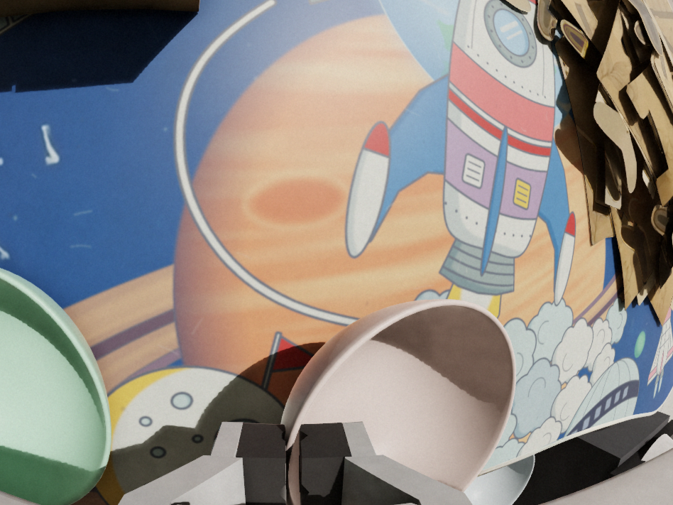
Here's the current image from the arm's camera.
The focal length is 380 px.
- Is the flat cardboard cutout at [603, 105] inside 0.09 m of the manipulator's finger tips?
= no
- sideways + vertical offset from gripper axis to the flattened brown cardboard at [659, 22]
Report lengths in metres.
= 0.227 right, 0.185 up
- 0.1 m forward along the gripper axis — would that still leave it short of the flattened brown cardboard at [659, 22]?
= no
